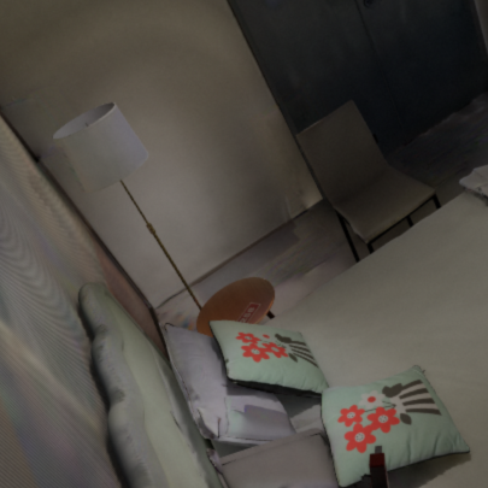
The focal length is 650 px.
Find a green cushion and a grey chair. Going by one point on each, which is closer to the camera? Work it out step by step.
Green cushion: pixel (372, 411), depth: about 209.3 cm
Grey chair: pixel (351, 158), depth: about 346.7 cm
Comparison: 209.3 < 346.7
Closer to the camera: green cushion
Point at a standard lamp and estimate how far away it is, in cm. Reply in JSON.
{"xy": [93, 166], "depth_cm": 305.9}
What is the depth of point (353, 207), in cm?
340.7
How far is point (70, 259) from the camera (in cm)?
296.6
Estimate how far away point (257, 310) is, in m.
3.228
